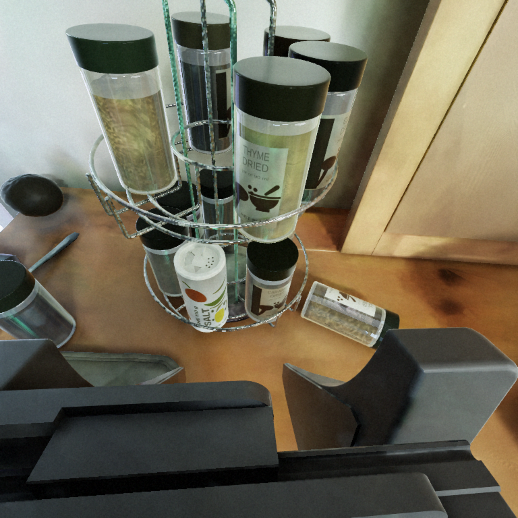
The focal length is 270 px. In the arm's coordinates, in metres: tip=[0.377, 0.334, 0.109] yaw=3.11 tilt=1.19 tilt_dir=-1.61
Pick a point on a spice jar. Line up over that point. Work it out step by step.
Spice jar: at (272, 301)
Spot straight below the gripper: (235, 411)
Error right in the image ≈ 0.034 m
Error up in the image ≈ 0.076 m
Image right, in the arm's axes = (cos(yaw), sin(yaw)) = (cos(3.11), sin(3.11)) = (-1.000, 0.032)
Image up, in the arm's axes = (-sin(yaw), cos(yaw)) = (-0.032, -1.000)
Move = error right × image right + error up × image up = 0.034 × (-1.000, 0.032) + 0.076 × (-0.032, -1.000) = (-0.036, -0.075) m
New position = tip + move = (0.377, 0.334) + (-0.036, -0.075) = (0.341, 0.259) m
Length of the move = √((-0.036)² + (-0.075)²) = 0.083 m
Lined up before moving (within 0.02 m)? 0.083 ≥ 0.02, so no
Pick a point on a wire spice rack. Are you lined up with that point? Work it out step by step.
Wire spice rack: at (235, 308)
Spot straight below the gripper: (235, 411)
Error right in the image ≈ 0.000 m
Error up in the image ≈ 0.101 m
Image right, in the arm's axes = (cos(yaw), sin(yaw)) = (cos(3.11), sin(3.11)) = (-1.000, 0.032)
Image up, in the arm's axes = (-sin(yaw), cos(yaw)) = (-0.032, -1.000)
Move = error right × image right + error up × image up = 0.000 × (-1.000, 0.032) + 0.101 × (-0.032, -1.000) = (-0.003, -0.101) m
New position = tip + move = (0.377, 0.334) + (-0.003, -0.101) = (0.374, 0.233) m
Length of the move = √((-0.003)² + (-0.101)²) = 0.101 m
Lined up (within 0.02 m)? 0.101 ≥ 0.02, so no
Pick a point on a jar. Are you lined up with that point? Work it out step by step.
Jar: at (112, 98)
Spot straight below the gripper: (235, 411)
Error right in the image ≈ -0.068 m
Error up in the image ≈ 0.118 m
Image right, in the arm's axes = (cos(yaw), sin(yaw)) = (cos(3.11), sin(3.11)) = (-1.000, 0.032)
Image up, in the arm's axes = (-sin(yaw), cos(yaw)) = (-0.032, -1.000)
Move = error right × image right + error up × image up = -0.068 × (-1.000, 0.032) + 0.118 × (-0.032, -1.000) = (0.064, -0.120) m
New position = tip + move = (0.377, 0.334) + (0.064, -0.120) = (0.441, 0.214) m
Length of the move = √(0.064² + (-0.120)²) = 0.136 m
Lined up (within 0.02 m)? 0.136 ≥ 0.02, so no
